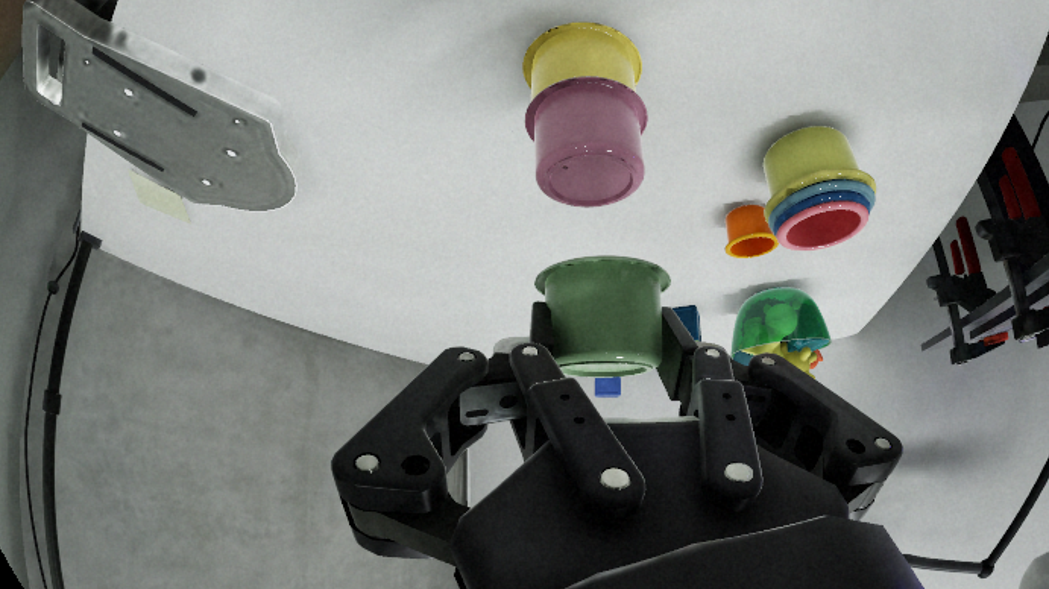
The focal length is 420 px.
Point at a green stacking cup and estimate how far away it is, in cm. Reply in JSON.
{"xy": [600, 289], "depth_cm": 14.5}
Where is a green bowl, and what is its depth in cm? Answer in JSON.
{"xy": [793, 307], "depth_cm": 48.0}
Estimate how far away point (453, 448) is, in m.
0.109
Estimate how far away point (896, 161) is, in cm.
25.3
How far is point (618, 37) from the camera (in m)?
0.192
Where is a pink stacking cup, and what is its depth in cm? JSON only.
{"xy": [570, 134], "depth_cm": 16.6}
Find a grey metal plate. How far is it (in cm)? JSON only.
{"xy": [178, 125], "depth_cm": 21.2}
